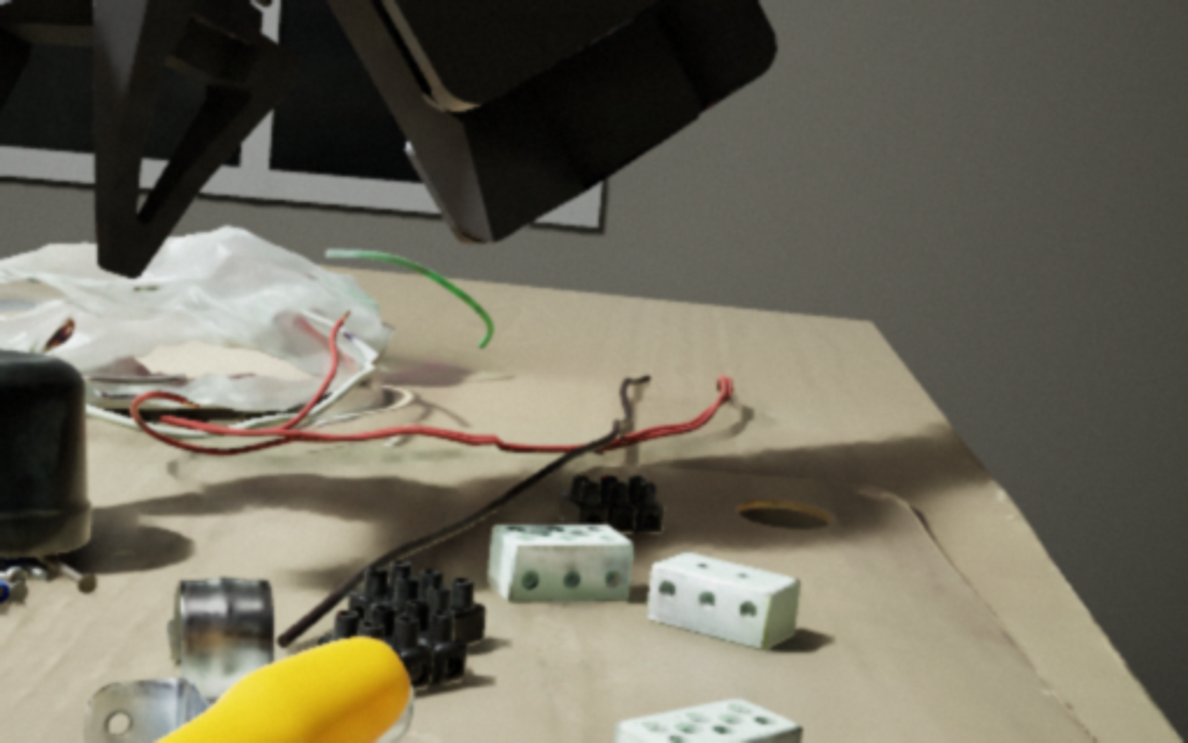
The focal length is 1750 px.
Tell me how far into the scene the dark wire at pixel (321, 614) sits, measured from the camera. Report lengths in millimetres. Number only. 454
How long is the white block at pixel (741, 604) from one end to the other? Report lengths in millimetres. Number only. 42
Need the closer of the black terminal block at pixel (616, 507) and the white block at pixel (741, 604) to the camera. white block
